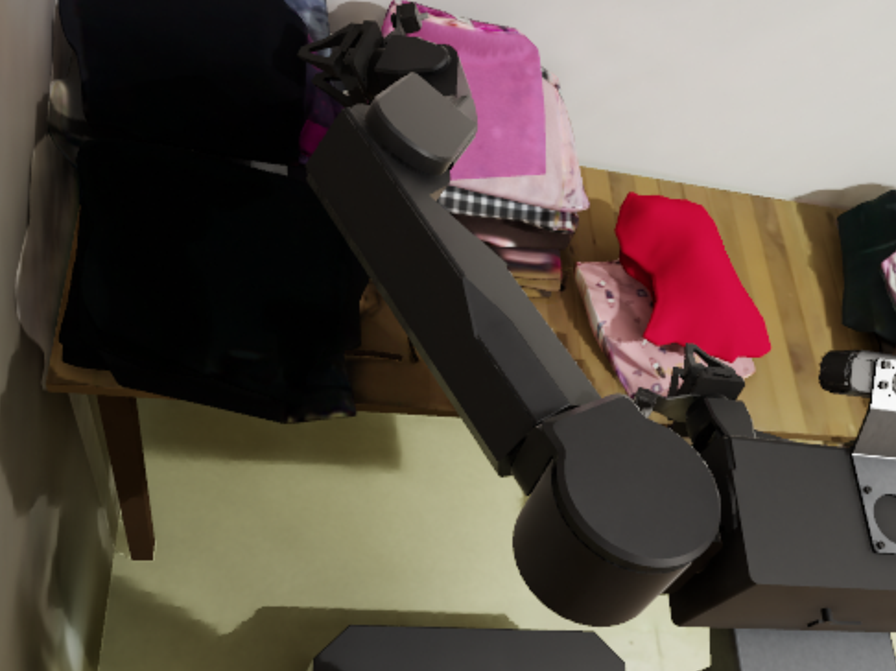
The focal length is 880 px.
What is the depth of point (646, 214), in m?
1.267
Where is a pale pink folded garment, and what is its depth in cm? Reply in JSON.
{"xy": [526, 190], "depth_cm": 118.1}
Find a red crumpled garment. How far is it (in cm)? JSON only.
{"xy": [725, 321], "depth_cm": 127.9}
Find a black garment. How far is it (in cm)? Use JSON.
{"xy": [240, 249], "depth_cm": 97.4}
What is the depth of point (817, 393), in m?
1.442
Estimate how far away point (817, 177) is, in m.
1.616
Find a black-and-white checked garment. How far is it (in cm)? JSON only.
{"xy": [522, 212], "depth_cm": 119.5}
